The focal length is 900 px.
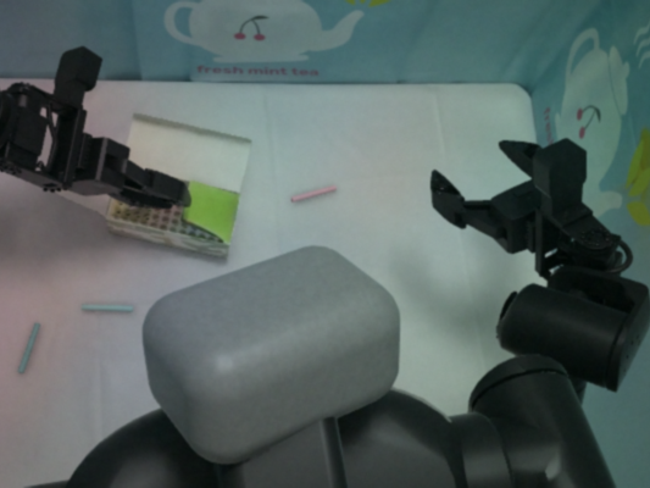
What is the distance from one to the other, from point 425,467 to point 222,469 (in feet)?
0.548

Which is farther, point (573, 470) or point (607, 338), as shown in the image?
point (607, 338)

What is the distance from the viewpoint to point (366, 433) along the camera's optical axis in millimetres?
652

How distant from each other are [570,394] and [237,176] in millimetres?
657

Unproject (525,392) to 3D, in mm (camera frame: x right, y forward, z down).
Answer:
(160, 726, 119)

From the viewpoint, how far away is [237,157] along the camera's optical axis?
50.04 inches

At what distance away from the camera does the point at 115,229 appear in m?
1.270

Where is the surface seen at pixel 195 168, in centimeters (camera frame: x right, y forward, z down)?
(-18.1, 125.9, -10.5)

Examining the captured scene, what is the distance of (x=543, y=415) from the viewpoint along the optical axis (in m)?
0.712

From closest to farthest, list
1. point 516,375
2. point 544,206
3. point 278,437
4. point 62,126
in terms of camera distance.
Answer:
point 278,437 → point 516,375 → point 544,206 → point 62,126

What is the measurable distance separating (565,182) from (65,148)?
57.2cm

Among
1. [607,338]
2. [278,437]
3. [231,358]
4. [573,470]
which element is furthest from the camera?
[607,338]

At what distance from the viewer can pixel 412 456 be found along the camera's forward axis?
65.2 centimetres

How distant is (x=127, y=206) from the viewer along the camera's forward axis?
4.109 ft

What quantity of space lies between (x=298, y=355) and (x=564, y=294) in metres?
0.449

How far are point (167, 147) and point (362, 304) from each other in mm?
761

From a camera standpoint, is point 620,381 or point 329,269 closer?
point 329,269

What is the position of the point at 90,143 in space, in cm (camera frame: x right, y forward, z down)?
(-27.6, 105.6, -11.9)

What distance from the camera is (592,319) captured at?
0.871 metres

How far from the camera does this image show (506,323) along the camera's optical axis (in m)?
0.904

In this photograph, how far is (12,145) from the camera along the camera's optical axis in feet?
3.196

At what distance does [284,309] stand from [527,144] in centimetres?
65.2

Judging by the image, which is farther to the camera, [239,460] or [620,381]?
[620,381]
